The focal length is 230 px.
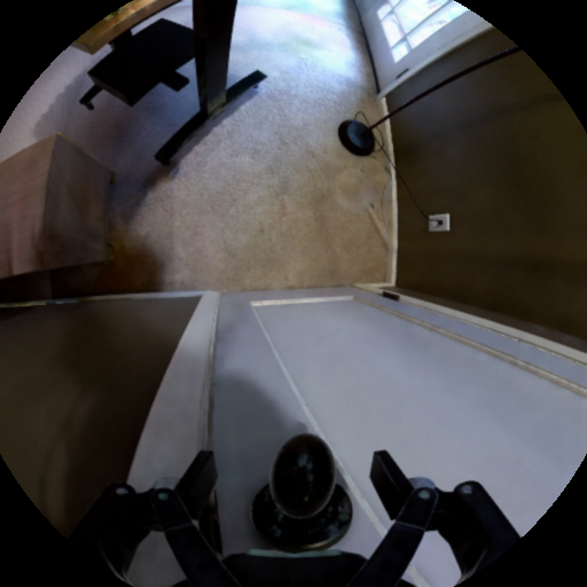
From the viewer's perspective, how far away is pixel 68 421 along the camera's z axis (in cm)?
13.7

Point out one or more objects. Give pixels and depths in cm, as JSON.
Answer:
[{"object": "floor lamp", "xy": [351, 139], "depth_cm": 92.6}]

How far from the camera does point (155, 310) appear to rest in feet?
2.041

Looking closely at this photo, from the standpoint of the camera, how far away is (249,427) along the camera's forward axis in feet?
0.646

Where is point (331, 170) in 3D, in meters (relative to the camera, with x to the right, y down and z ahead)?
(0.181, -0.582, 0.972)

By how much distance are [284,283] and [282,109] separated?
0.845 metres

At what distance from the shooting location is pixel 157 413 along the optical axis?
183mm

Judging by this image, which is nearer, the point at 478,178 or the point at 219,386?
the point at 219,386

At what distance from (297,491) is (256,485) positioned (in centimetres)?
8.1

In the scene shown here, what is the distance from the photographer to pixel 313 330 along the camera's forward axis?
0.520 metres

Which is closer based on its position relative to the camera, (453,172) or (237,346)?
(237,346)

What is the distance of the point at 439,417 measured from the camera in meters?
0.202

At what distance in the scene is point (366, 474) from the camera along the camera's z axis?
0.483 feet

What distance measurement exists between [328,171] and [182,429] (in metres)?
1.093

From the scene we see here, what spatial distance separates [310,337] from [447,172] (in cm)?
84.8

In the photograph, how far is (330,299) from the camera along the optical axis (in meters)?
0.831

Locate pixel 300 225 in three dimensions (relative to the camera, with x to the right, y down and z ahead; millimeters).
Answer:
(33, -299, 979)

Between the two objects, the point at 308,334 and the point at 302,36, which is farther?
the point at 302,36
